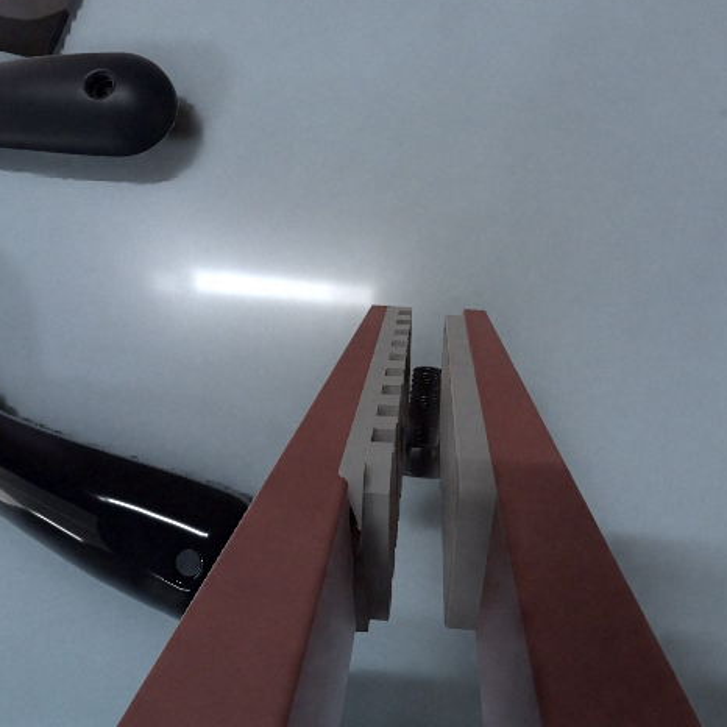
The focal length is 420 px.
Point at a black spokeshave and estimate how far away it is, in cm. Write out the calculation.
Pixel: (30, 109)
Edges: (45, 56), (45, 152)
Apparent size = 152 - 56 = 96 px
True size ~ 2.2 cm
Depth = focal length * true size / apparent size = 420 * 2.2 / 96 = 9.6 cm
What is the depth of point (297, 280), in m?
0.104
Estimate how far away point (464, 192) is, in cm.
10.7
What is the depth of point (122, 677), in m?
0.091
